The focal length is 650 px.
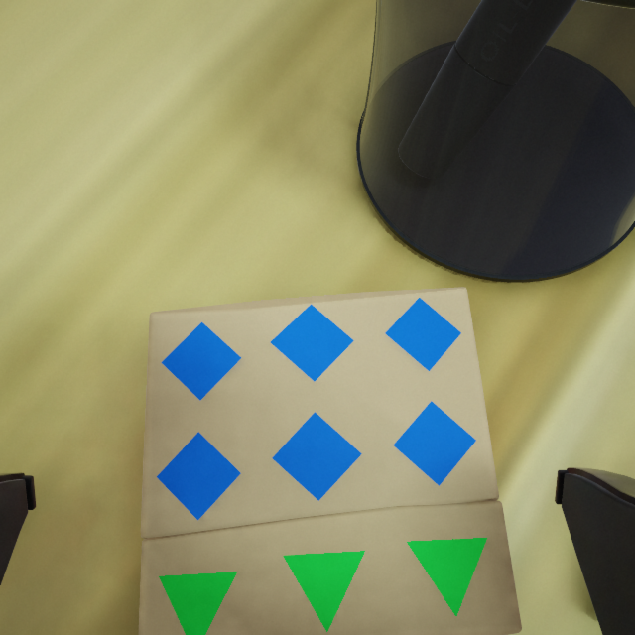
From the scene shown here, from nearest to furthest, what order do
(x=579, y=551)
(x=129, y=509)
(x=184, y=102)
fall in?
(x=579, y=551) < (x=129, y=509) < (x=184, y=102)

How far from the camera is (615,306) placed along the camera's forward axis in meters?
0.169

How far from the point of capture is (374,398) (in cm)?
10.3

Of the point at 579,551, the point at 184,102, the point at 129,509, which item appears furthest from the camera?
the point at 184,102

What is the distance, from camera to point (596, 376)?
0.161 m

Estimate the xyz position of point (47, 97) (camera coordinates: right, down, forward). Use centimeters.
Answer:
(-8.3, -6.8, 20.0)

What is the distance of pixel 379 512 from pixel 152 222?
11.6 cm

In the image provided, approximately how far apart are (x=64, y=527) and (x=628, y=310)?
0.489ft

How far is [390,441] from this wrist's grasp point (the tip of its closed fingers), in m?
0.017

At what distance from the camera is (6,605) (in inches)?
5.69

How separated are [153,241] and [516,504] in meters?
0.115

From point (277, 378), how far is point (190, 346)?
1.5 cm

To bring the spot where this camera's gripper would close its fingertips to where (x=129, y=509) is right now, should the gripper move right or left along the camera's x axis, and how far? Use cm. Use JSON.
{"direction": "left", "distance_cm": 4.1}

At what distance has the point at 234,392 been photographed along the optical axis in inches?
4.09

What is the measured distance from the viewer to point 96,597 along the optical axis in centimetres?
14.5

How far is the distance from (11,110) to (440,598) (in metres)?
0.185

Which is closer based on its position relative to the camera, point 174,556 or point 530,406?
point 174,556

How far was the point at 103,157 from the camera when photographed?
0.626 ft

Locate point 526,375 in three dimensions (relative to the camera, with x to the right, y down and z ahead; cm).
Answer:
(5.2, 1.4, 16.2)

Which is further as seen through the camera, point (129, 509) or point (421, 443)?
point (129, 509)

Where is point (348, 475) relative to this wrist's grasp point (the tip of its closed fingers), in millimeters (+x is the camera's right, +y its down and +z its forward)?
(8, -1, 5)

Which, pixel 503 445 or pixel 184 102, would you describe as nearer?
pixel 503 445

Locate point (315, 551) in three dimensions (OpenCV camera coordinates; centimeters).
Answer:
(0.0, 3.4, 9.5)

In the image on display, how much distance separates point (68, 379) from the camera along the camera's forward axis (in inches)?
6.48

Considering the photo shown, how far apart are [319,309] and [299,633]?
1.94 inches

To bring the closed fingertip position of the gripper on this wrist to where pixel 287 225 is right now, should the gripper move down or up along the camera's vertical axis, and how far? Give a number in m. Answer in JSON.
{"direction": "up", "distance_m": 0.050}

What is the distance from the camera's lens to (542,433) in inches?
6.16
